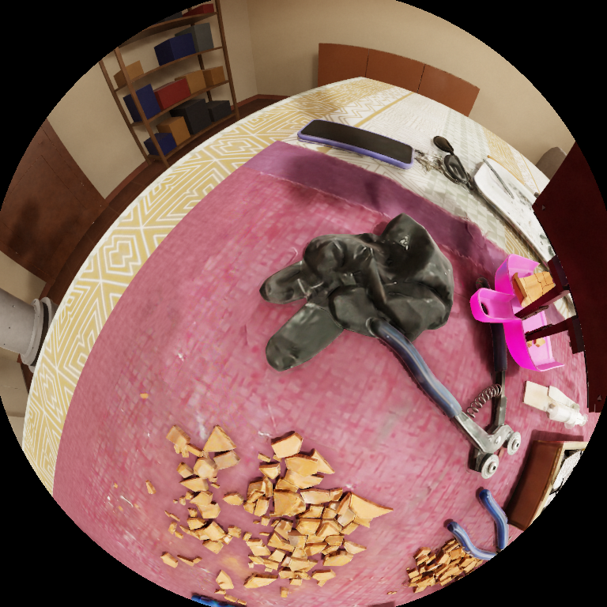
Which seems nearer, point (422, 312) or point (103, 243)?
point (422, 312)

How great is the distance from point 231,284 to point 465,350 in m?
0.20

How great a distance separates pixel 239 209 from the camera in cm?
19.9

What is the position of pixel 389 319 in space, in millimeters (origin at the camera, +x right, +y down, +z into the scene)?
(65, 12, 156)

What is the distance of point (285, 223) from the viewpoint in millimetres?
191

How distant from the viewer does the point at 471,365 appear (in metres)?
0.14

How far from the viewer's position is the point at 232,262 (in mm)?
176

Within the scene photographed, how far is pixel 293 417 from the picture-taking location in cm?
13.4

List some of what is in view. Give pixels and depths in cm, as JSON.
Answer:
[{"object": "phone", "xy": [365, 141], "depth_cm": 23.7}, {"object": "shard", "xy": [283, 449], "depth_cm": 12.0}, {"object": "blue-handled wheeled nippers", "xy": [484, 454], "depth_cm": 10.4}, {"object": "black rubber glove", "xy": [405, 288], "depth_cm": 13.5}]

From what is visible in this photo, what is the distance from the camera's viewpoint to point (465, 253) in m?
0.18

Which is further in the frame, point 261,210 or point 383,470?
point 261,210

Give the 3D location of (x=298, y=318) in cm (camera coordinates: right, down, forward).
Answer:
(-0.4, 1.0, 15.4)

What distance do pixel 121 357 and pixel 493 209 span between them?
19.22 inches

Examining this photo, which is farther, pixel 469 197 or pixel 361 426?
pixel 469 197

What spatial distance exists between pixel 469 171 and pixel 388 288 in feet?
1.08

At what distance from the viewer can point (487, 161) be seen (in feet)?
0.77

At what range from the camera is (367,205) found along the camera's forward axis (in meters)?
0.20

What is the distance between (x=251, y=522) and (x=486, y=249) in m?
0.35
